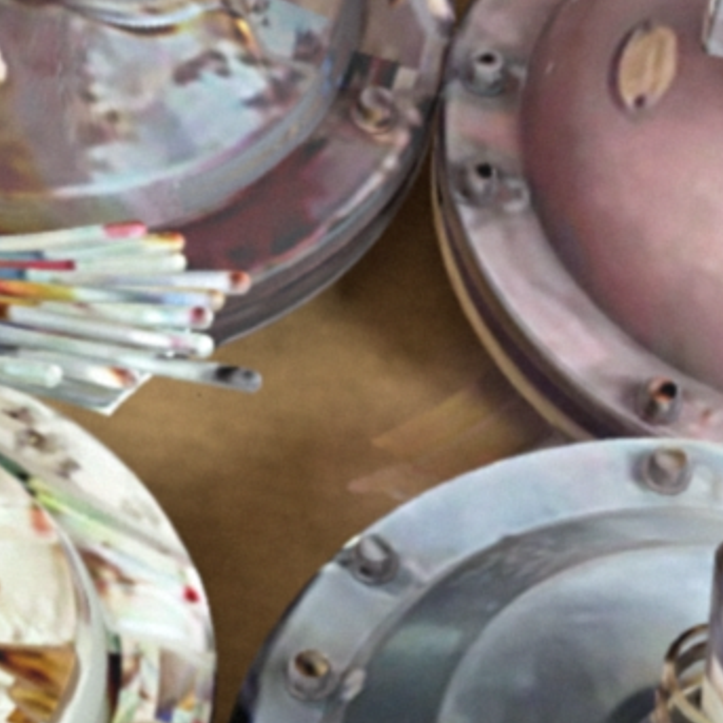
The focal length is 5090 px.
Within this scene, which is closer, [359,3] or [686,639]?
[686,639]

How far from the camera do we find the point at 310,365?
1190 mm

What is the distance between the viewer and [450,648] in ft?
3.505

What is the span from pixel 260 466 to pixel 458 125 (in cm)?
9.1

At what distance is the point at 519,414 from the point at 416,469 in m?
0.030

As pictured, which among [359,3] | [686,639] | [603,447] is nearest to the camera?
[686,639]

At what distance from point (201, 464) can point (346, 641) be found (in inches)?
3.96

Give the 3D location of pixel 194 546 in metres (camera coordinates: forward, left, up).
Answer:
(1.158, 0.038, -0.042)

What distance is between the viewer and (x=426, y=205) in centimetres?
122.0

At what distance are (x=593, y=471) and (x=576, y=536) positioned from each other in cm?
2.3

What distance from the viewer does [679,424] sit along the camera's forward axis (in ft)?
3.717

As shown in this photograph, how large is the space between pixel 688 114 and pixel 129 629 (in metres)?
0.179

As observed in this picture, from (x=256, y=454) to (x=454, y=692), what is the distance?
13.4 cm

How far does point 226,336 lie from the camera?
1164 mm

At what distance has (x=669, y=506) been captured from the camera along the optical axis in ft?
3.649

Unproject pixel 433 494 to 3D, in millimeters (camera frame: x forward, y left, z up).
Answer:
(1107, -16, -29)

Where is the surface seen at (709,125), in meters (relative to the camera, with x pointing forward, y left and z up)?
(1.147, -0.078, 0.053)

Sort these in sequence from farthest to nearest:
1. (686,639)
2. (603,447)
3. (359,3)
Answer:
(359,3), (603,447), (686,639)

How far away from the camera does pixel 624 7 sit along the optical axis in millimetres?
1174

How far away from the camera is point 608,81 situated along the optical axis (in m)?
1.161

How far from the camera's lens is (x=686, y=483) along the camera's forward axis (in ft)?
3.655

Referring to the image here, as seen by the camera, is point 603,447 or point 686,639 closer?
point 686,639
